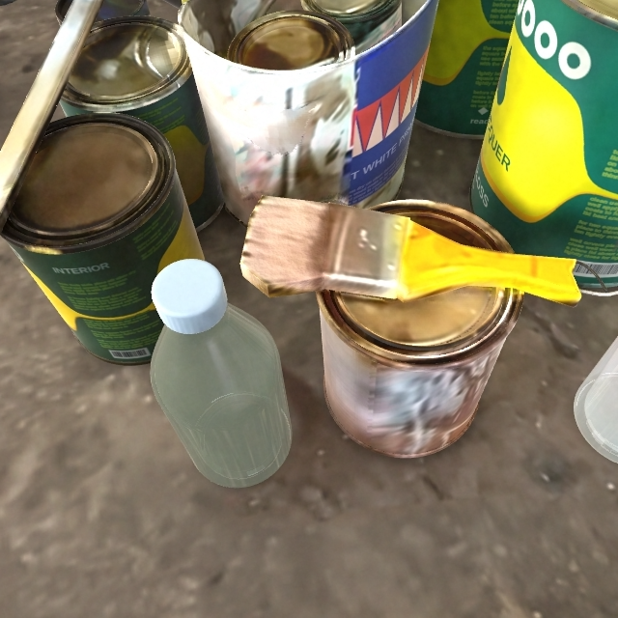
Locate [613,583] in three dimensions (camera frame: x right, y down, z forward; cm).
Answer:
(17.6, 15.8, 35.1)

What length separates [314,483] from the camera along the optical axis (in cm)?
39.0

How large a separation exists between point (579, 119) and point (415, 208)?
0.114 m

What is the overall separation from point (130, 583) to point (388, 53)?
0.350 meters

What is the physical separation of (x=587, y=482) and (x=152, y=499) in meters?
0.276

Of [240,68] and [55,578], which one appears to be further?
[55,578]

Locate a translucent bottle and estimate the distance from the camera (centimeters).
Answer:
[240, 382], 29.4 centimeters

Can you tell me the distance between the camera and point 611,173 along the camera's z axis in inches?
14.68

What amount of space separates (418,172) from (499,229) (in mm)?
104

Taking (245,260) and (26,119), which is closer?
(245,260)

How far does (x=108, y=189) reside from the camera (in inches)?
14.09

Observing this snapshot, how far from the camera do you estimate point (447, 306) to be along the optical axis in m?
0.311

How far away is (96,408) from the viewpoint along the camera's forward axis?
42.5 cm

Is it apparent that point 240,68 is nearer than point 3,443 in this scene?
Yes

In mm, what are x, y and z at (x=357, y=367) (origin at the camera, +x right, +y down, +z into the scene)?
(25, 30, 315)

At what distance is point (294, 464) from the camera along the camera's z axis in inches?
15.64

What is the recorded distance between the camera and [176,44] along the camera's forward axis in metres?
0.429

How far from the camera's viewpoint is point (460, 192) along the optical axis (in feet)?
1.717

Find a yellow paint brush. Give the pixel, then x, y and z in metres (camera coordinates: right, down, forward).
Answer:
(284, 257), at (-0.013, -0.026, 0.310)

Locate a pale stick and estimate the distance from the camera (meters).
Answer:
(34, 109), 0.366 meters
